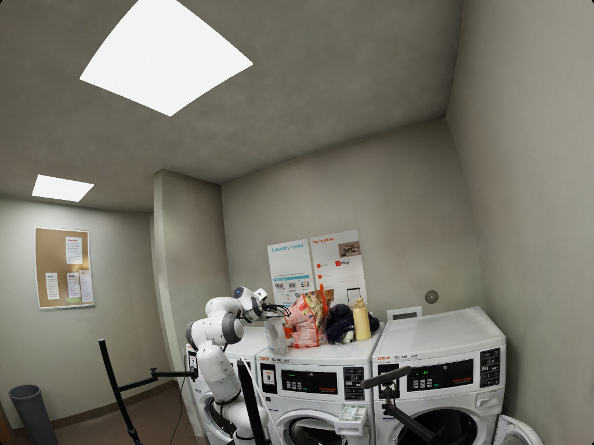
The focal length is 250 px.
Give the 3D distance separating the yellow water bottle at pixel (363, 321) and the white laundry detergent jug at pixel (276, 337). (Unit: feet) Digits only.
1.7
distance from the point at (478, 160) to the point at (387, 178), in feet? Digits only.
2.5
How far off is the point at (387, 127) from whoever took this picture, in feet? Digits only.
6.0
